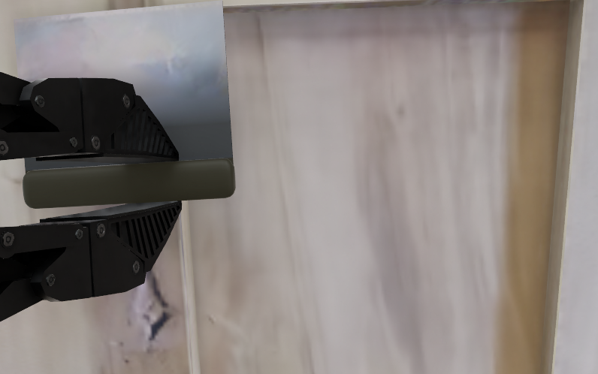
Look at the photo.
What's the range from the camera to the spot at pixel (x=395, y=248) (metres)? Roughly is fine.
0.24 m

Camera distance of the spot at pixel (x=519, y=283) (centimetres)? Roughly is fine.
24 cm

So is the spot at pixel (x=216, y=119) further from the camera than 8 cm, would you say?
yes

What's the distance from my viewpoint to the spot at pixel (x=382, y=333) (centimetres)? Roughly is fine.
25 cm

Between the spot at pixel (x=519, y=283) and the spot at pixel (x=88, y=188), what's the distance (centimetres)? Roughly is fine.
24 cm

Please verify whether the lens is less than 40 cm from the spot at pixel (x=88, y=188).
yes

